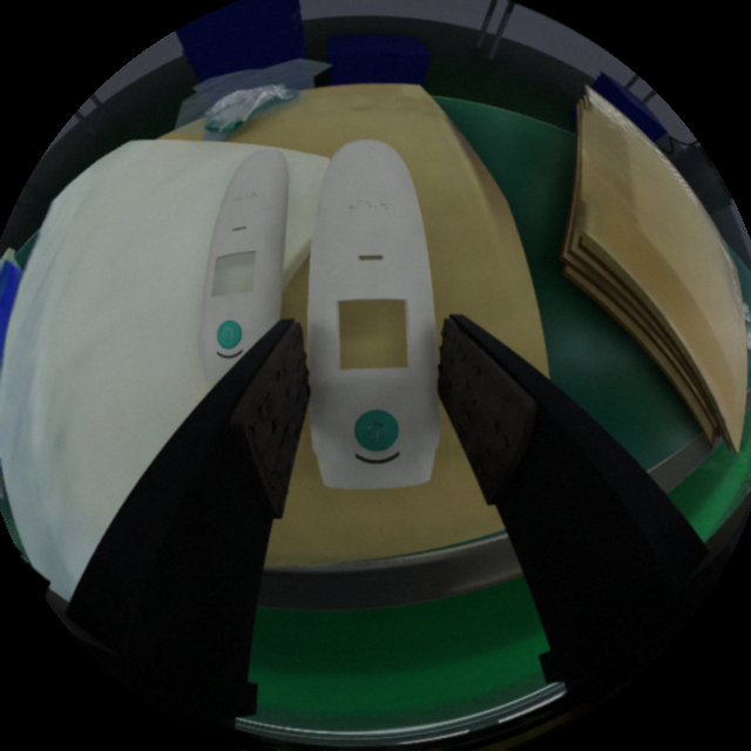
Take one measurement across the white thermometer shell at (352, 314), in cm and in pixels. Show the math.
Physical size ≈ 3.8 cm
Endpoints: (307, 315), (433, 313)
Apparent size = sqrt((433 - 307)^2 + (315 - 313)^2) = 126 px
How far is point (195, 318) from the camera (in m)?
0.110
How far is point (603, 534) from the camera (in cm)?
1.9
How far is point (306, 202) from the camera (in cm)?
11.5
